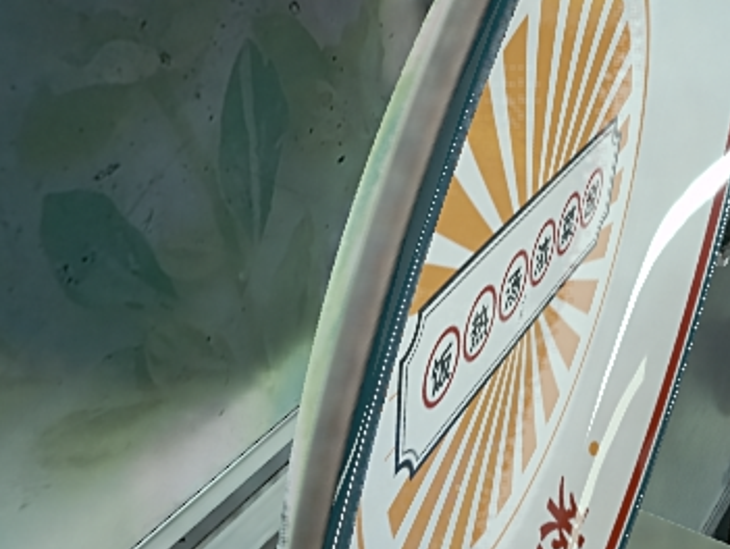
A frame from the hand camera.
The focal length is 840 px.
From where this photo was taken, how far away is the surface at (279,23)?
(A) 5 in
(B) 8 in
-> B
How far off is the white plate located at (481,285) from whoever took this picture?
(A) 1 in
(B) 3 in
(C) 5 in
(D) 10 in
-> C
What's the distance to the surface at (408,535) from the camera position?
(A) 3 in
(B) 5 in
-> B
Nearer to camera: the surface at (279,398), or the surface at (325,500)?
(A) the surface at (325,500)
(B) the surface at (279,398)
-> A
